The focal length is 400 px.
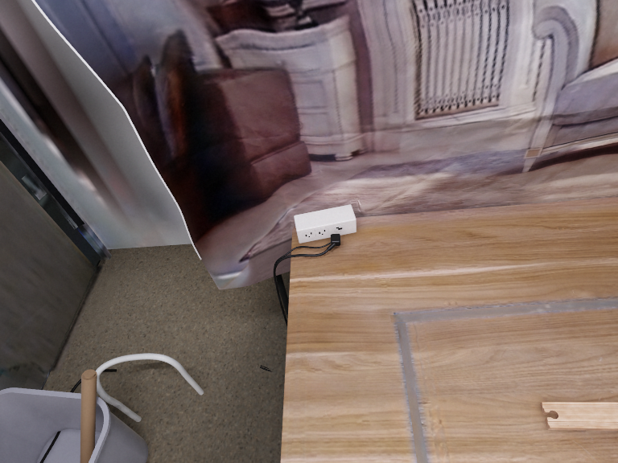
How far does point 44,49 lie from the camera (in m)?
1.364

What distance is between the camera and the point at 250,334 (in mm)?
1748

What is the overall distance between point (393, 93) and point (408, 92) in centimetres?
2.6

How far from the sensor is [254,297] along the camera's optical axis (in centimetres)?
187.3

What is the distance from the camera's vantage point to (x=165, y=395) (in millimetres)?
1612

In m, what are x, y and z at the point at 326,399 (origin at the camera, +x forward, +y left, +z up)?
(0.681, -0.030, -0.288)

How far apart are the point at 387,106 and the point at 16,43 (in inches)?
54.49

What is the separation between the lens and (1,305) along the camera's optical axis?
1.519 metres

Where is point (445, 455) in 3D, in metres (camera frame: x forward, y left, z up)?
(0.606, -0.209, -0.343)

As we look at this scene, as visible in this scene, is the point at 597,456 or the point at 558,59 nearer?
the point at 597,456

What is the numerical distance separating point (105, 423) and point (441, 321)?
106.7cm

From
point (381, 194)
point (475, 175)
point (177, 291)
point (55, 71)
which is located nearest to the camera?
point (475, 175)

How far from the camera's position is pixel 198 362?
1.691 metres

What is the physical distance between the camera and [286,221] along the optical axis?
0.966 m

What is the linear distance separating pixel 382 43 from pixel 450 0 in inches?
4.22

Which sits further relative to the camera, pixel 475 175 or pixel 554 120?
pixel 475 175

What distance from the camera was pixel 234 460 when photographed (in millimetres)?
1424
